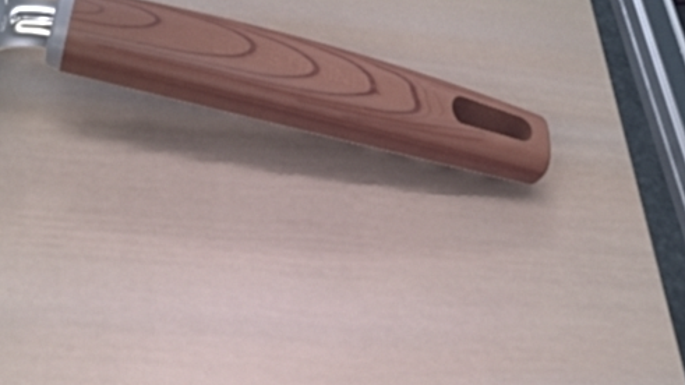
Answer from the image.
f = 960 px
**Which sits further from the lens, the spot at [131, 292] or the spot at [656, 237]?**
the spot at [656, 237]

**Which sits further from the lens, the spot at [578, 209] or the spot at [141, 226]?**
the spot at [578, 209]

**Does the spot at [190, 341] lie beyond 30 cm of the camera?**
no

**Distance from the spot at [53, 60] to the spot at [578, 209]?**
13.3 cm

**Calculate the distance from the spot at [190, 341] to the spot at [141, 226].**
2.9 cm

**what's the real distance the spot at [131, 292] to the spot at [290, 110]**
5.4 cm

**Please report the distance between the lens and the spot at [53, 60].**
20.7 cm

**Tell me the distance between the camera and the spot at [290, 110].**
21.8 cm

